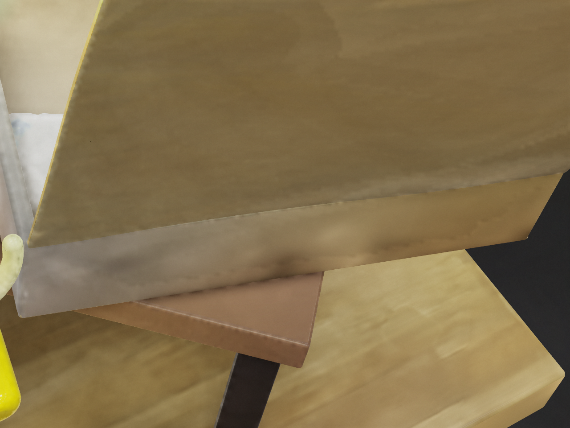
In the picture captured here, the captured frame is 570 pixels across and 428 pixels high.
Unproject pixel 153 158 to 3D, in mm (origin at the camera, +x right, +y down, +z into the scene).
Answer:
(-45, -19, 456)

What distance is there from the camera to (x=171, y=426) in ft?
2.341

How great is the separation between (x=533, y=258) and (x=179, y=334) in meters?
1.258

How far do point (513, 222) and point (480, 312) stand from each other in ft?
0.599

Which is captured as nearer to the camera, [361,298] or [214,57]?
[214,57]

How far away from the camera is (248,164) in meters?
0.486

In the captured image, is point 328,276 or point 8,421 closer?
point 8,421

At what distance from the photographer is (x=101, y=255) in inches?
21.35

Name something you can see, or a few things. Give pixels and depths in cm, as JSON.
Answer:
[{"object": "stand", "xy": [284, 325], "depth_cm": 58.6}]

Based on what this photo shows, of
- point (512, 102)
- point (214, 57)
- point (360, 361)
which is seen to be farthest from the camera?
point (360, 361)

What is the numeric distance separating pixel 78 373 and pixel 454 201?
245 mm

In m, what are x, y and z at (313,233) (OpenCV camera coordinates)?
(0.012, 0.009, 0.578)

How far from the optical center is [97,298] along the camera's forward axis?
1.862 feet

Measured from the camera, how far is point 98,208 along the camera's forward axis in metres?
0.493

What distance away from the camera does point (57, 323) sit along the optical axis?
0.738m

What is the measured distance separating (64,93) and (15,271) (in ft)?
1.091

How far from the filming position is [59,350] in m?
0.728

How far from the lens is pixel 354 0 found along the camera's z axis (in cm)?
37.3
